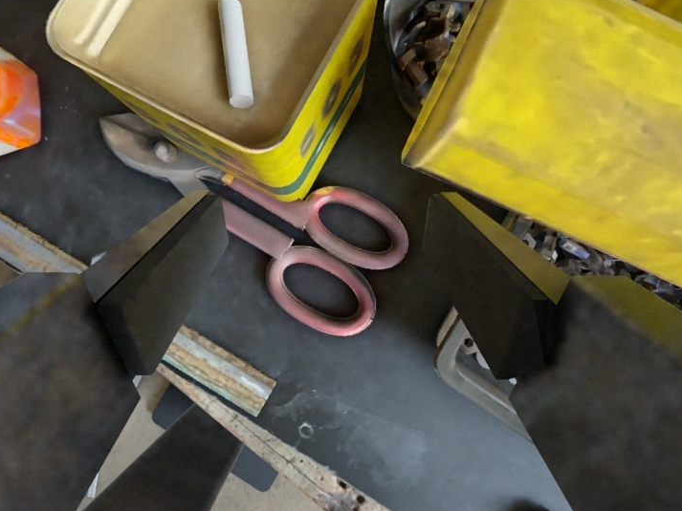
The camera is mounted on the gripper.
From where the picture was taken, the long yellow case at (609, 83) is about 4.4 inches away.
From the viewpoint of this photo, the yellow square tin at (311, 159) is 7.8 inches away.
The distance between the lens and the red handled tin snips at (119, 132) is 8.9 inches.
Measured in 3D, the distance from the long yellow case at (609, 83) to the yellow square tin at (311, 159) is 5.8 inches.
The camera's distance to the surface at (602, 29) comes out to 4.4 inches.
